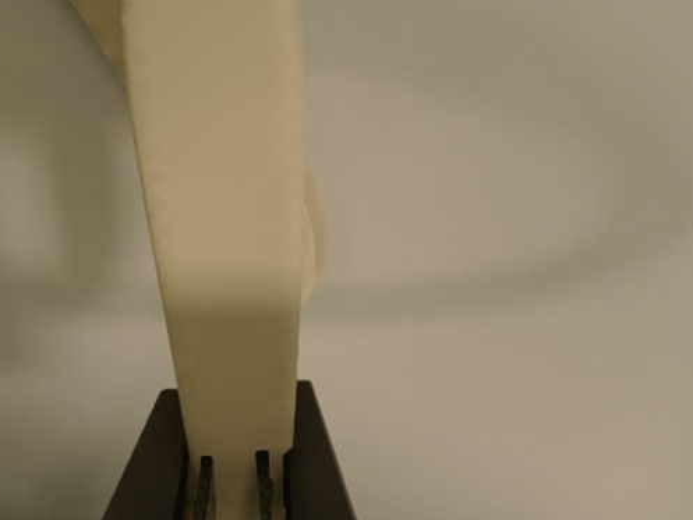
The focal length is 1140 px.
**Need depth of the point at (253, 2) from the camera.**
78 mm

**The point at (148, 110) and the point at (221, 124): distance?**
6 mm

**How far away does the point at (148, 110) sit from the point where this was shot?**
84 mm

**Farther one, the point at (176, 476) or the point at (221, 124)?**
The point at (176, 476)

